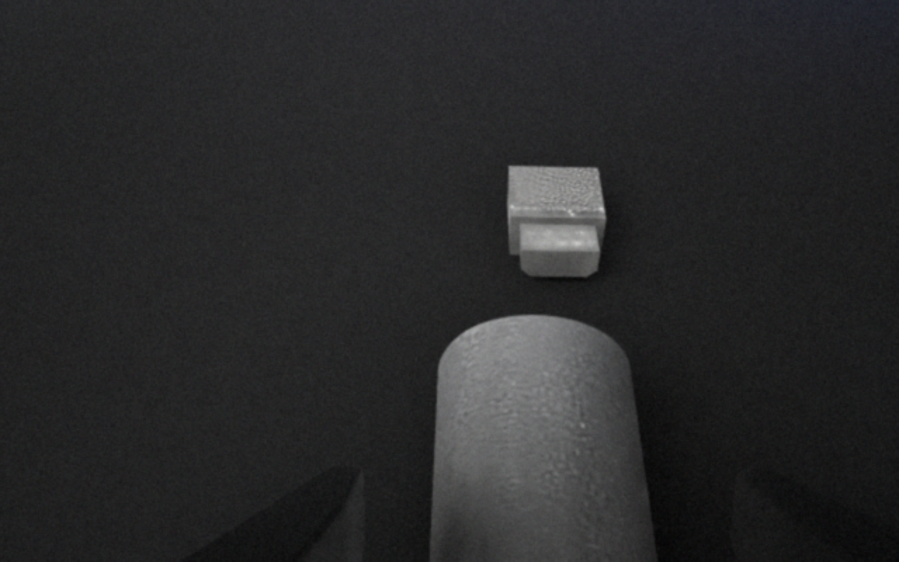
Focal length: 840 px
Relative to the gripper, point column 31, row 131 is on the left.
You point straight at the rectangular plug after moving 0.4 inches to the right and 1.0 inches up.
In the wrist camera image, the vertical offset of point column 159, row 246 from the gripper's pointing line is 0.5 inches up.
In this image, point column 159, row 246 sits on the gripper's left.
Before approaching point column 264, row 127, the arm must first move 2.6 inches to the left and 1.5 inches up.
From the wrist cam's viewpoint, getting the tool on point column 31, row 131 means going up.
